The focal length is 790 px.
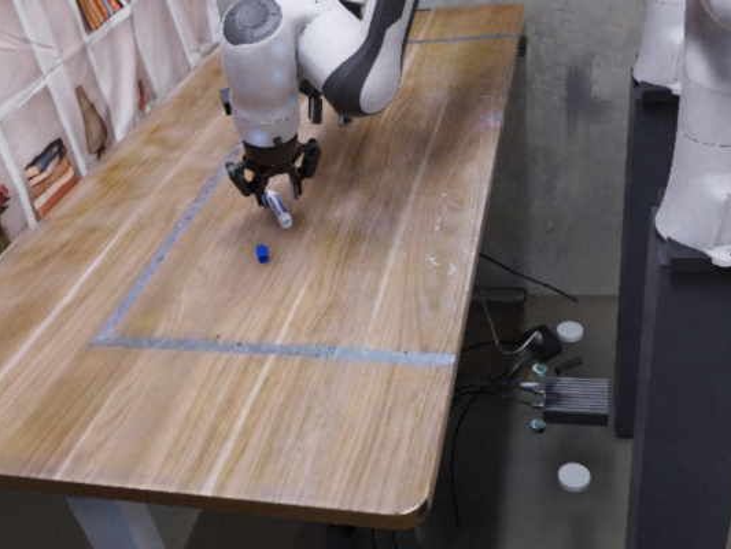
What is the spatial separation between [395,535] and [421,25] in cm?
117.0

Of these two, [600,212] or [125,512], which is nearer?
[125,512]

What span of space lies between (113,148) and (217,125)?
0.204 m

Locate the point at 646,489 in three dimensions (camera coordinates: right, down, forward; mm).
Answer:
(441, 337, 1234)

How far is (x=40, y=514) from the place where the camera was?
1.942 metres

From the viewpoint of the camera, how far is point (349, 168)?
4.315ft

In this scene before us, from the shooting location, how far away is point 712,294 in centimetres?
99.8

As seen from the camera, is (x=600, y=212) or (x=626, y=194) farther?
(x=600, y=212)

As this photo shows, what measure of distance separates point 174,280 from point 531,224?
1.339 meters

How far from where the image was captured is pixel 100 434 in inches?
34.66

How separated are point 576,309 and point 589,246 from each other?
0.628 feet

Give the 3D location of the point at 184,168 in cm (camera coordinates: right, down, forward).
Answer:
(-32.2, -18.9, 140.5)

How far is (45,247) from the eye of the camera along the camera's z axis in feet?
4.074

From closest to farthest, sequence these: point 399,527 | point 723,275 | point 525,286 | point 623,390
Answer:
point 399,527 < point 723,275 < point 623,390 < point 525,286

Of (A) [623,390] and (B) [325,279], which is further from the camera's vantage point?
(A) [623,390]

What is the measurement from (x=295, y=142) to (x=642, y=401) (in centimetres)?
65.4

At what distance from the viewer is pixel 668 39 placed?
1.319 meters

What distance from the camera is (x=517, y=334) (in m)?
2.229

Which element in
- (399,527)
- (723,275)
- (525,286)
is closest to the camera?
(399,527)

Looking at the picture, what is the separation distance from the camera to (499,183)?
7.112ft

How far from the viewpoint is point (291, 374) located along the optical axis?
917 millimetres

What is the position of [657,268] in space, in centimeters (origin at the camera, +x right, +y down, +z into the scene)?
(37.7, -0.8, 101.3)

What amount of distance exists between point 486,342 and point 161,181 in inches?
44.98
